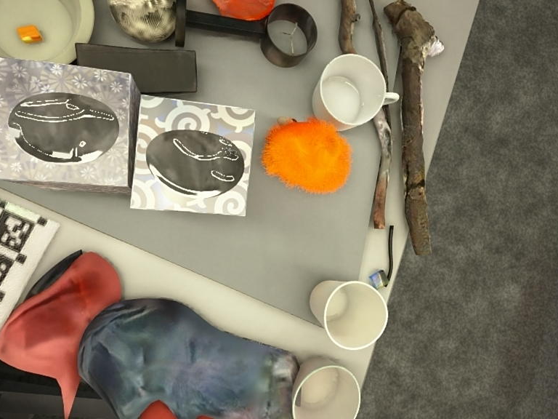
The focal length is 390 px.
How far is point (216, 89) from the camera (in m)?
0.522
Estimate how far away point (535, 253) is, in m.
1.508
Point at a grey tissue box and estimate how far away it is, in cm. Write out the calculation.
Position in the image: (172, 172)
Opposite edges: (135, 151), (250, 162)
Apparent size = √((250 − 135)² + (162 − 151)²) = 116 px
Actual size ≈ 10.9 cm
Distance from the camera = focal length × actual size / apparent size = 390 × 10.9 / 116 = 36.6 cm
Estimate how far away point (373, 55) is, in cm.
57.6
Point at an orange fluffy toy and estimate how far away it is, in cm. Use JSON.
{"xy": [320, 158], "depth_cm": 46.2}
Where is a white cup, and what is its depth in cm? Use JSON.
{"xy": [340, 310], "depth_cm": 54.0}
